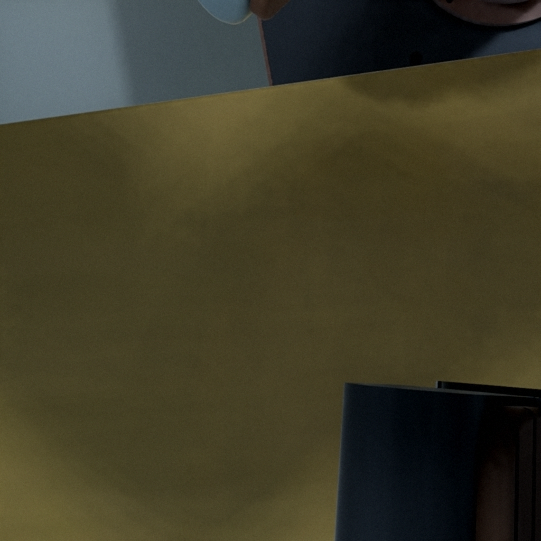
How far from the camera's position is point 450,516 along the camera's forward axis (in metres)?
0.044

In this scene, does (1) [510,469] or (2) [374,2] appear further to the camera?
(2) [374,2]

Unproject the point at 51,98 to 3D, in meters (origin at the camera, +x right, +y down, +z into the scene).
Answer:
(-0.318, -0.251, 0.876)

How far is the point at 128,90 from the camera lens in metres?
0.866

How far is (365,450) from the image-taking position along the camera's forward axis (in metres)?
0.047

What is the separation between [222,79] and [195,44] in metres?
0.061

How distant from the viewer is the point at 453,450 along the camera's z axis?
1.78 inches

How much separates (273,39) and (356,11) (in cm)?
8.2

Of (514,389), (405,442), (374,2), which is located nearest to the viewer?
(405,442)

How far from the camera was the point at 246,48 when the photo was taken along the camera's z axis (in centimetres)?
84.5

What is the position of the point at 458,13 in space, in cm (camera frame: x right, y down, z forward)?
(17.1, -23.3, 54.6)

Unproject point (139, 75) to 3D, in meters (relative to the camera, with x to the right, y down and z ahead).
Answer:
(-0.188, -0.278, 0.861)

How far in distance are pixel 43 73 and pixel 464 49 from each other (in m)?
0.599

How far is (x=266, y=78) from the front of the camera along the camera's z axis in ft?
2.792

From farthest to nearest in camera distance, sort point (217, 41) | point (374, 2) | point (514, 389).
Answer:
1. point (217, 41)
2. point (374, 2)
3. point (514, 389)

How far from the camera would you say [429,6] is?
0.558 m

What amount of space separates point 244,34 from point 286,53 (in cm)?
29.8

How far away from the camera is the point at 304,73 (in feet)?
1.893

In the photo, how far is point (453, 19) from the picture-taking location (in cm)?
55.9

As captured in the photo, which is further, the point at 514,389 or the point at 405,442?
the point at 514,389

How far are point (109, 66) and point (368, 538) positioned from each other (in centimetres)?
90.6

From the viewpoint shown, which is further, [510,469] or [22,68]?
[22,68]

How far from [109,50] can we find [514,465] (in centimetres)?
90.9
